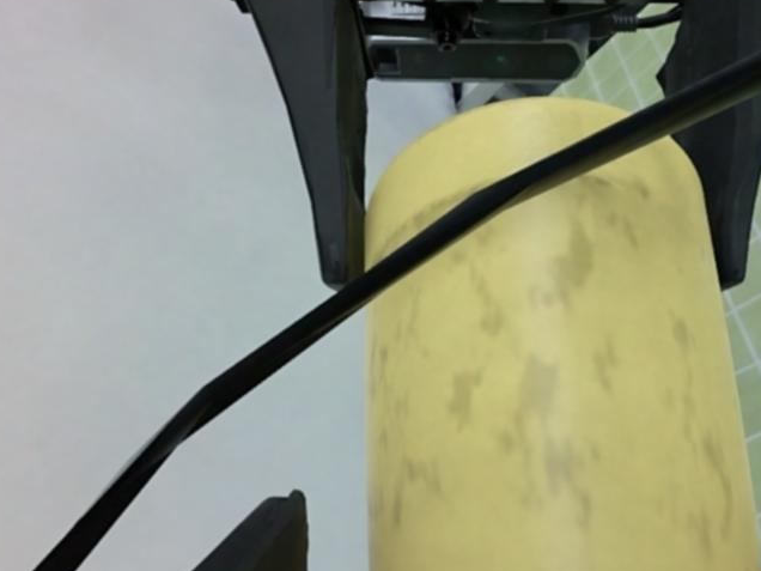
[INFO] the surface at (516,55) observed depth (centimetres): 21.5
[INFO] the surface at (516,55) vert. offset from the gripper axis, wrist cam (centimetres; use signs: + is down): -8.5
